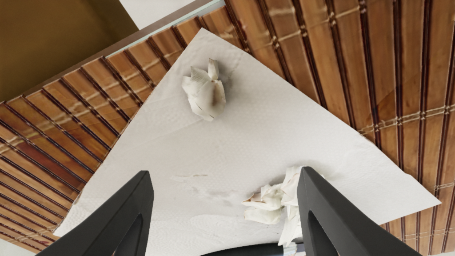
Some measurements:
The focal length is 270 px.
Operator: Report the depth value at the crumpled off-white chunk at pixel (x=277, y=194). [cm]
Robot: It's roughly 18.0 centimeters from the lens.
Operator: is the crumpled off-white chunk at pixel (x=277, y=194) on the gripper's right side
Robot: yep
Operator: How far is the fingertip position from the small off-white jagged fragment at pixel (x=207, y=95)? [cm]
Robot: 4.3 centimeters away.
Operator: Nearest to the fingers out of the spot at (x=381, y=217) and the spot at (x=1, y=229)?
Robot: Looks like the spot at (x=381, y=217).
Operator: Under 10 centimeters from my fingertips to the spot at (x=262, y=44)?
Robot: yep
